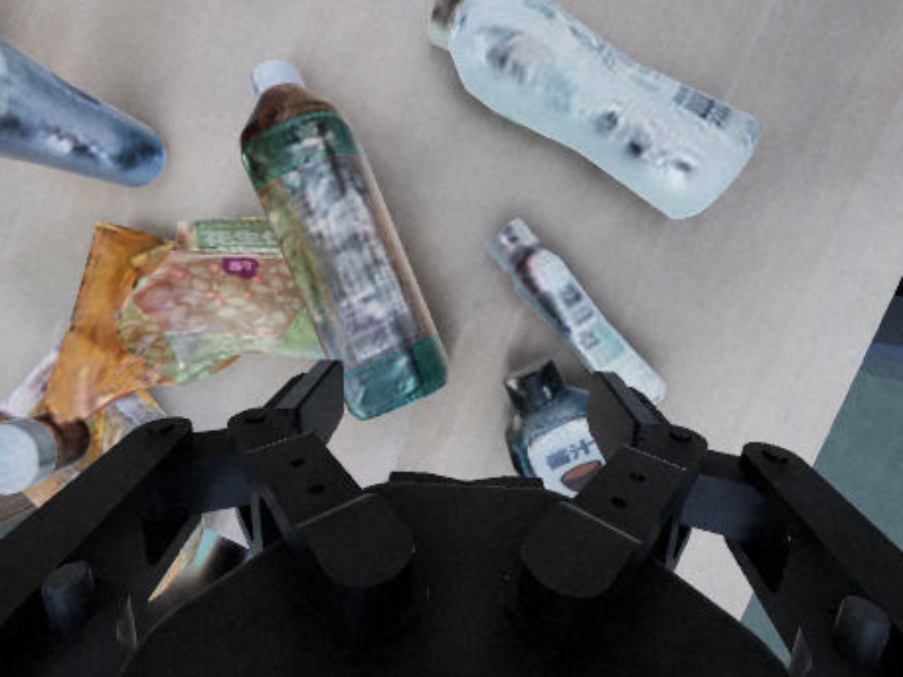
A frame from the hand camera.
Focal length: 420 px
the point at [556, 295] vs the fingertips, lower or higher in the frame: higher
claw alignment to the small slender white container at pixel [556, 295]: right by 2.1 inches, up by 0.3 inches
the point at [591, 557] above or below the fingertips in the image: below
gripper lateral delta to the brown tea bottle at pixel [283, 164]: left by 3.9 inches
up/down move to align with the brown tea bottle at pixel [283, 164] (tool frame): up by 3.3 inches
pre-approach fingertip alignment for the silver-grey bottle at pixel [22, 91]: left by 8.1 inches, up by 4.5 inches
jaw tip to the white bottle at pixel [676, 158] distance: 6.6 inches
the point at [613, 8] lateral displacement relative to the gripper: right by 3.8 inches
